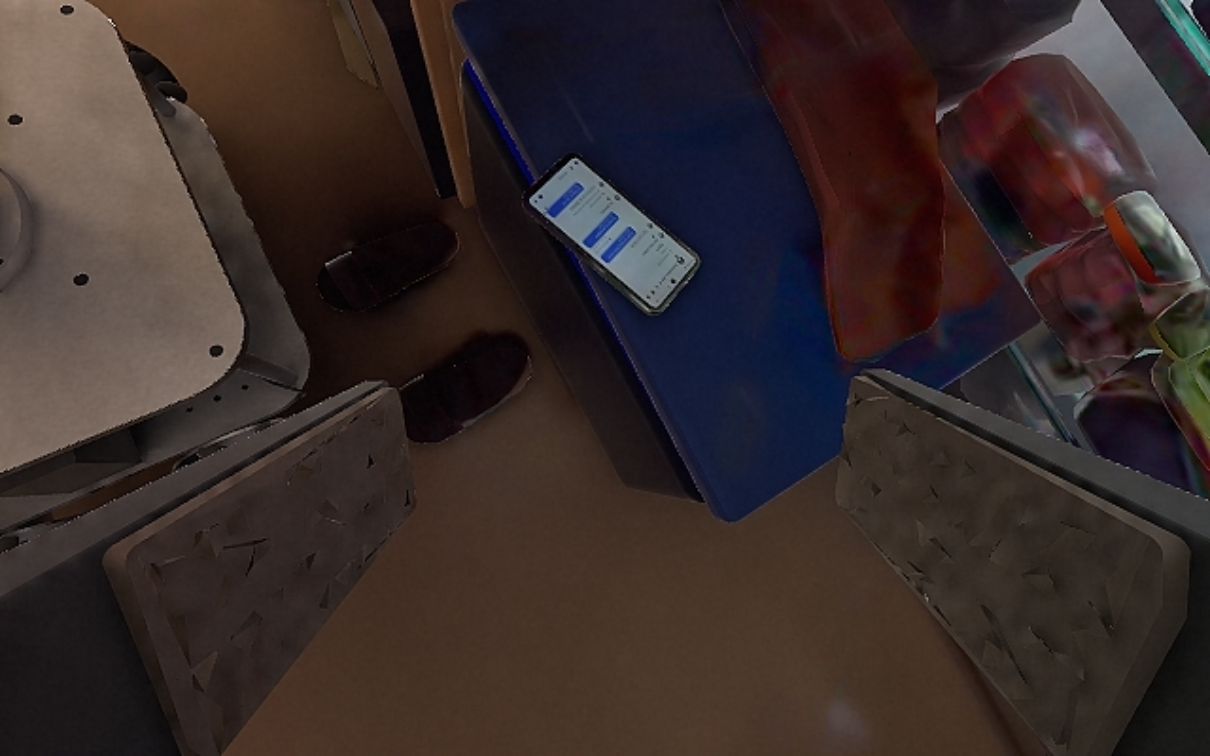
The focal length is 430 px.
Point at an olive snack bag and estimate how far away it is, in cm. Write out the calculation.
Pixel: (1192, 320)
Edges: (1175, 302), (1202, 351)
Span in pixels = sqrt((1202 - 1175)**2 + (351 - 302)**2) = 56 px
Actual span ~ 5.5 cm
Depth = focal length * actual span / span in pixels = 430 * 5.5 / 56 = 42.2 cm
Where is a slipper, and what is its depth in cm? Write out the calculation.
Pixel: (373, 269)
Edges: (321, 296), (453, 230)
Span in pixels = sqrt((453 - 321)**2 + (296 - 230)**2) = 148 px
Actual span ~ 24.7 cm
Depth = focal length * actual span / span in pixels = 430 * 24.7 / 148 = 71.8 cm
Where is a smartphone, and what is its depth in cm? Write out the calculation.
Pixel: (609, 248)
Edges: (542, 175), (679, 290)
Span in pixels = sqrt((679 - 542)**2 + (290 - 175)**2) = 179 px
Actual span ~ 17.0 cm
Depth = focal length * actual span / span in pixels = 430 * 17.0 / 179 = 40.8 cm
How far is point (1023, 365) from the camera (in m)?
0.587
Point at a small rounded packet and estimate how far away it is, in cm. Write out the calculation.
Pixel: (1137, 233)
Edges: (1120, 196), (1175, 283)
Span in pixels = sqrt((1175 - 1120)**2 + (283 - 196)**2) = 103 px
Actual span ~ 10.7 cm
Depth = focal length * actual span / span in pixels = 430 * 10.7 / 103 = 44.7 cm
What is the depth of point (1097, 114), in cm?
51.5
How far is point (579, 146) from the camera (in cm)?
43.6
